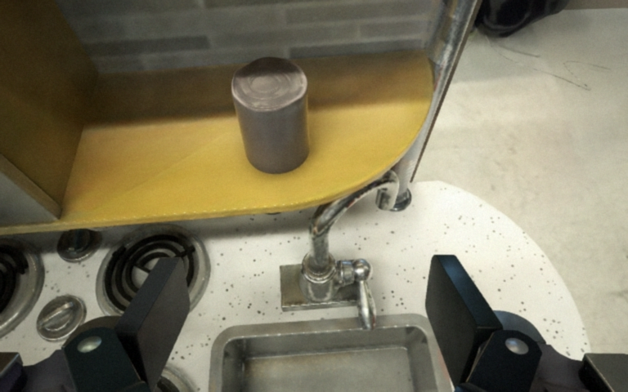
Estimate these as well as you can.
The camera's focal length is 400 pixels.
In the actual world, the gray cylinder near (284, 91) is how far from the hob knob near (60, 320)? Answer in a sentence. They're about 40.8 cm apart.
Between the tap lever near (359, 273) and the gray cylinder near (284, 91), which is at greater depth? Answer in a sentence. The tap lever lies farther out.
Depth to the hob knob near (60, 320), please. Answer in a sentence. I'd say 45.6 cm.
